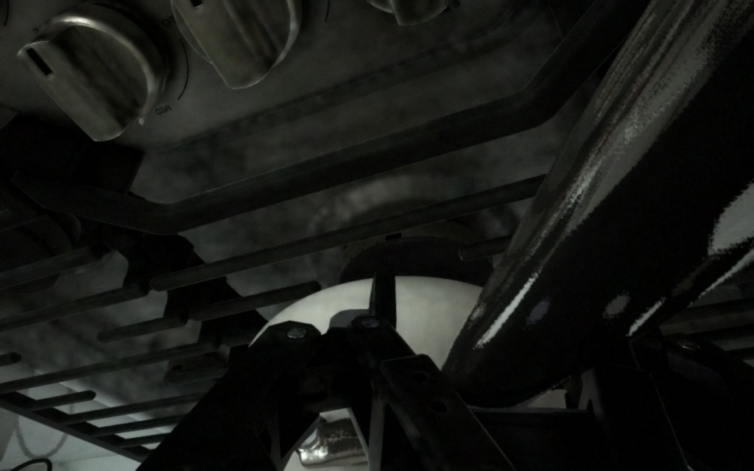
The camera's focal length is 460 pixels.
how far to strafe and how far to raise or lower to aim at the hob grate at pixel (587, 41)
=> Right by 42 mm, up by 87 mm
fingertips to pixel (199, 35), forward component along the gripper's pointing direction only?
=> ~6 mm
camera to the hob grate at pixel (587, 41) distance pls
=> ~155 mm
